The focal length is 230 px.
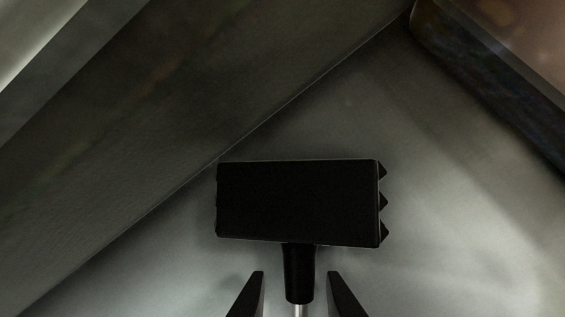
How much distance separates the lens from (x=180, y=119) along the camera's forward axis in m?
0.069

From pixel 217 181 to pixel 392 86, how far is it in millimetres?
87

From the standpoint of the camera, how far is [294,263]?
0.088m

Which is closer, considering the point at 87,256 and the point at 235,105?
the point at 235,105

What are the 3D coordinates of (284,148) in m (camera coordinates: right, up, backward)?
(0.001, 0.005, -0.116)

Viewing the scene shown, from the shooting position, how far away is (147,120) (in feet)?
0.204

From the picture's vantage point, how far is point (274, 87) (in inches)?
3.37

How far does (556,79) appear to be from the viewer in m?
0.067

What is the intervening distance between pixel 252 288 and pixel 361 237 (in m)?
0.043

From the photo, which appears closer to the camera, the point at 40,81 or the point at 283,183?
the point at 40,81

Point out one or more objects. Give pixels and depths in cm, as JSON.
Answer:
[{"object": "black meat mallet", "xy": [345, 212], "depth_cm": 7.6}]

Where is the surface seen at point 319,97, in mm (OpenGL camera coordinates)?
(18, 30, -114)

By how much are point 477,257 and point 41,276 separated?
0.628 feet

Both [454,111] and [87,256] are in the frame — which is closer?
[454,111]

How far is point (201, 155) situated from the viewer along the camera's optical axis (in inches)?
3.92

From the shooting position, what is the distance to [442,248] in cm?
9.3

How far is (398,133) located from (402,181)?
0.021 meters

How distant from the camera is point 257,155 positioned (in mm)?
120
